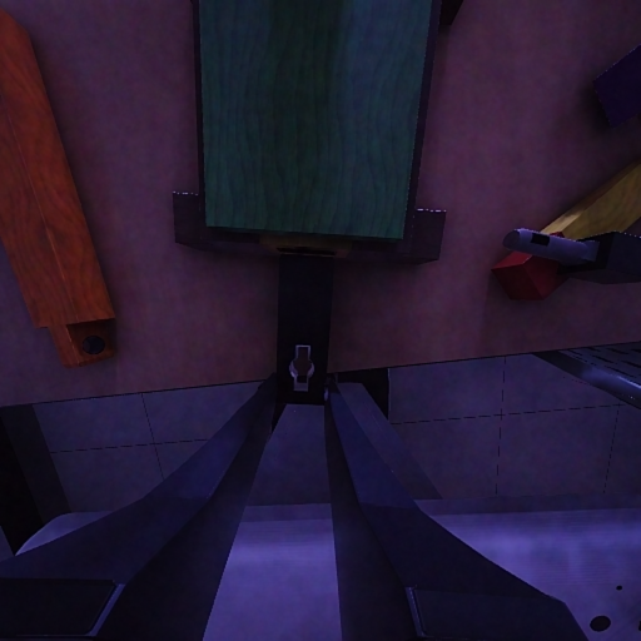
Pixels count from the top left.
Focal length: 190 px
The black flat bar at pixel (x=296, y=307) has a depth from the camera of 3.6 inches.
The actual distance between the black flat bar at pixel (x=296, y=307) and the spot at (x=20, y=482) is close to 78.8 inches.
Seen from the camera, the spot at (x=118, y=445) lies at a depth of 38.6 inches.
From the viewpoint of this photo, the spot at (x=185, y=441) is 38.6 inches away.
